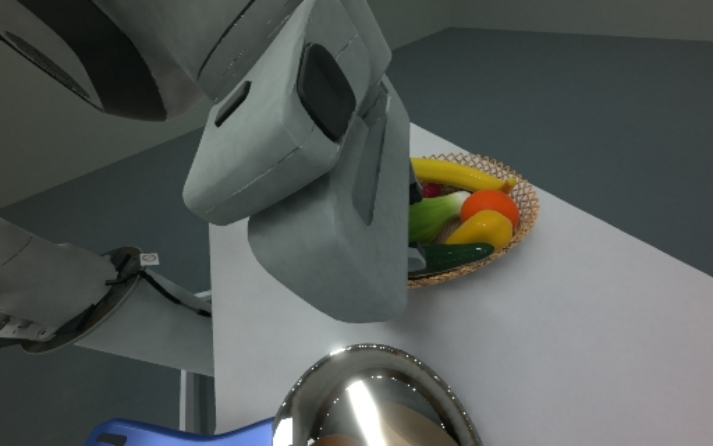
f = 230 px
Distance of the yellow banana located at [422, 167] from the lens? Answer in a sentence. -> The yellow banana located at [422, 167] lies at roughly 15.5 in from the camera.
Distance of the spot at pixel [568, 291] from the lens? Answer in a sentence. -> The spot at pixel [568, 291] lies at roughly 11.3 in from the camera.
Distance of the yellow vegetable located at [499, 237] from the lens? Answer in a sentence. -> The yellow vegetable located at [499, 237] lies at roughly 10.4 in from the camera.
Distance of the spot at pixel [202, 414] from the lens? Answer in a sentence. -> The spot at pixel [202, 414] lies at roughly 37.4 in from the camera.
Distance of the spot at pixel [372, 388] from the lens? Answer in a sentence. -> The spot at pixel [372, 388] lies at roughly 10.4 in from the camera.
